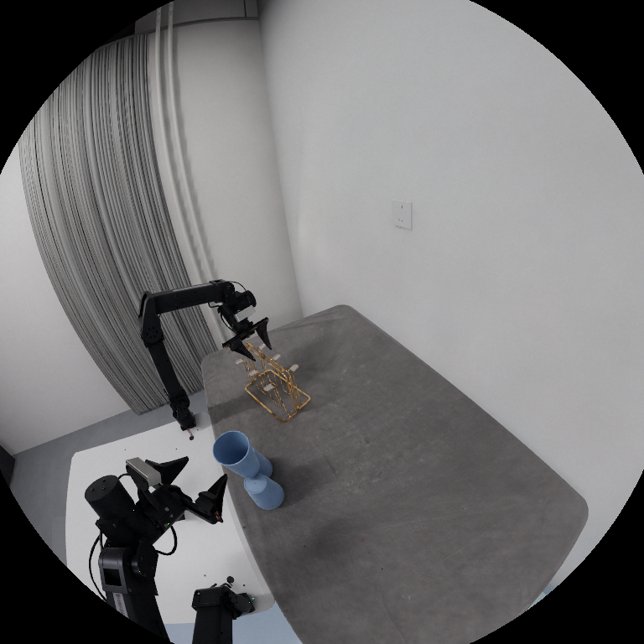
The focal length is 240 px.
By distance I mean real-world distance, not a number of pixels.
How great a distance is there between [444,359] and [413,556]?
0.619m

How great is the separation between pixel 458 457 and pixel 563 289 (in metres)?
0.498

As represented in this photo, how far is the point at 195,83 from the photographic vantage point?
2.683ft

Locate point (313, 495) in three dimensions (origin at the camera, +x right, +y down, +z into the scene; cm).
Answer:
(-2.2, 43.8, 50.6)

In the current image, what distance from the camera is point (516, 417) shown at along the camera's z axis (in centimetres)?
52.7

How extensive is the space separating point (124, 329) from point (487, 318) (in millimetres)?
1960

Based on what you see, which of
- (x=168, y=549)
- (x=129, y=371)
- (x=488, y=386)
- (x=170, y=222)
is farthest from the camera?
(x=129, y=371)

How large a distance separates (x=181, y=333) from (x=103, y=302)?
2.046ft

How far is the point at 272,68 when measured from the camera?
2.846ft

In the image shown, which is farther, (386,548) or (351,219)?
(351,219)

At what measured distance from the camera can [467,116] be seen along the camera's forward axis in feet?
1.151

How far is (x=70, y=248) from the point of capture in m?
0.873

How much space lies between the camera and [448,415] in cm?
64.2

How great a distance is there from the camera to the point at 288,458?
60.4 cm

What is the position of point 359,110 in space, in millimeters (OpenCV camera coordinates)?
(129, -732, 613)

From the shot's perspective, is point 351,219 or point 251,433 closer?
point 251,433

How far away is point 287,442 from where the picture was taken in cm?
64.9
